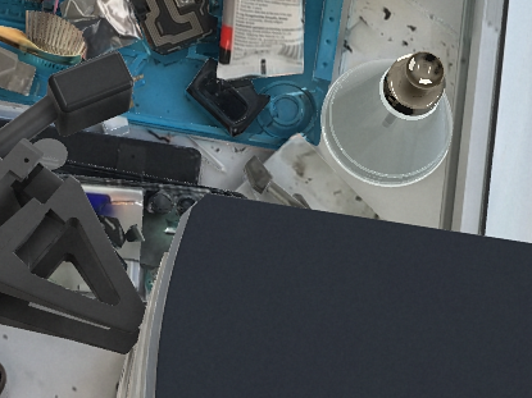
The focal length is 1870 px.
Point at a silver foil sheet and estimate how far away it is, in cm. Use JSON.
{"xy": [108, 9], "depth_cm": 114.0}
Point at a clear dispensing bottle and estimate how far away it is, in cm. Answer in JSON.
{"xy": [373, 147], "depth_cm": 110.3}
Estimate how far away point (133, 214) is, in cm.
109.7
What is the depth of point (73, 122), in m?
0.987
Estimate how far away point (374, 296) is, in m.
0.843
